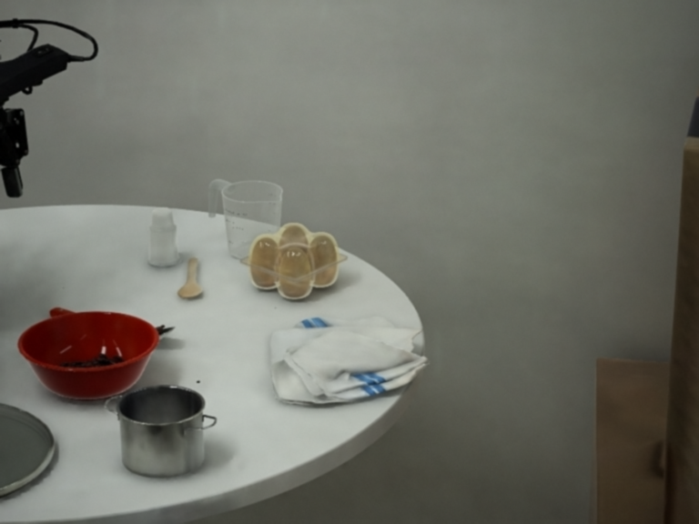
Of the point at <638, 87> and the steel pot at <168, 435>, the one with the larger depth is the point at <638, 87>.
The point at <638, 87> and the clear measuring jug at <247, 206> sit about 0.57 m from each other.
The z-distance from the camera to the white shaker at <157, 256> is 2.91 m.
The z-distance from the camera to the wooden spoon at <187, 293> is 2.83 m.
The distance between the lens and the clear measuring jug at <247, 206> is 2.90 m.
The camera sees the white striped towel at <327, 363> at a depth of 2.58 m.
